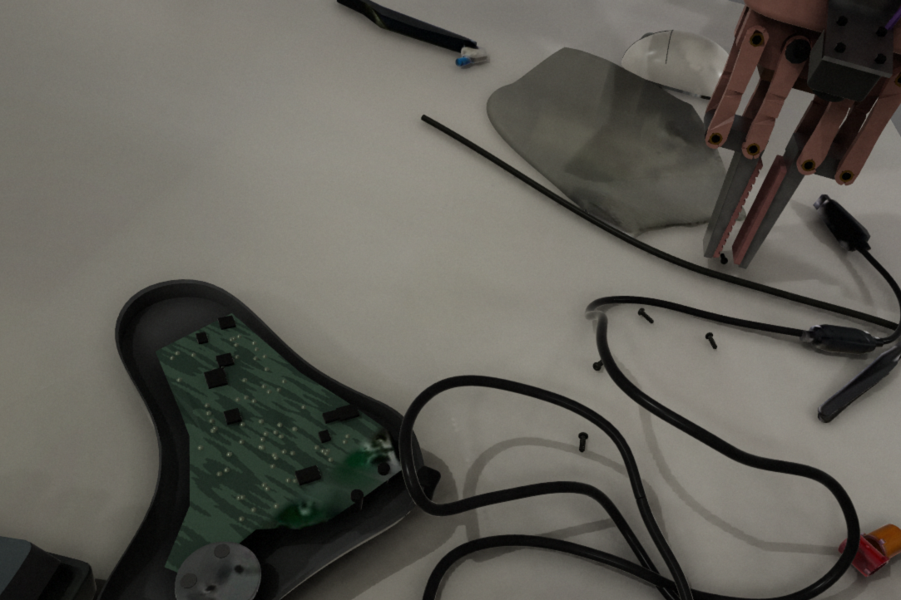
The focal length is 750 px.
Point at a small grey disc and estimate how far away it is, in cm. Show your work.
Position in the image: (210, 585)
Opposite edges: (174, 581), (260, 581)
Apparent size = 260 - 174 = 86 px
True size ≈ 2.2 cm
Depth = focal length · true size / apparent size = 750 · 2.2 / 86 = 19.2 cm
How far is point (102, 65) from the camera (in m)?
0.454
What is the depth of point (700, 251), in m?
0.426
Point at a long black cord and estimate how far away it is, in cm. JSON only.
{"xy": [546, 192], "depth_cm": 43.6}
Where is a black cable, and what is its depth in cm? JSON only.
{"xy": [825, 336], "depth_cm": 36.6}
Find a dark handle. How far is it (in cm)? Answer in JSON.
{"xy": [390, 17], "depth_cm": 58.1}
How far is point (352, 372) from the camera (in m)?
0.299
